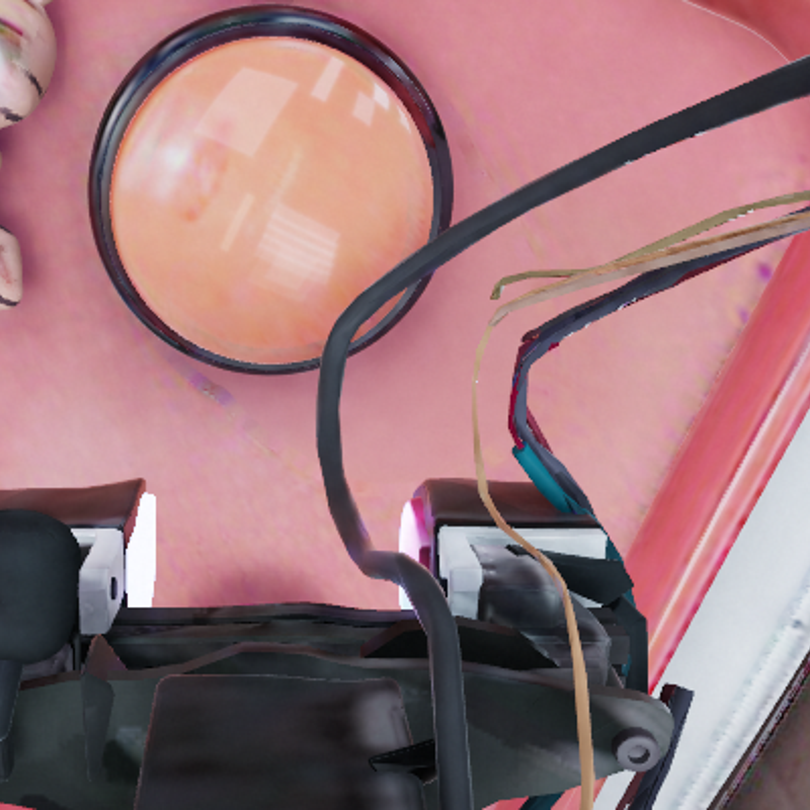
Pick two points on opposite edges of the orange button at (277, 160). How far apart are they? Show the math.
Physical span ≈ 8.5 cm
Opposite edges: (134, 315), (386, 44)
Span in pixels = √((386 - 134)² + (315 - 44)²) = 370 px
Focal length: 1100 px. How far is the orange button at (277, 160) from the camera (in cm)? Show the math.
Depth = focal length × physical span / span in pixels = 1100 × 8.5 / 370 = 25.3 cm
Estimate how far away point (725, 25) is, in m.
0.26
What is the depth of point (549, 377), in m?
0.29
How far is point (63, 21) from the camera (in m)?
0.26
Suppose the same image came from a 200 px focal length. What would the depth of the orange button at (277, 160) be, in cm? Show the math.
Depth = focal length × physical span / span in pixels = 200 × 8.5 / 370 = 4.6 cm
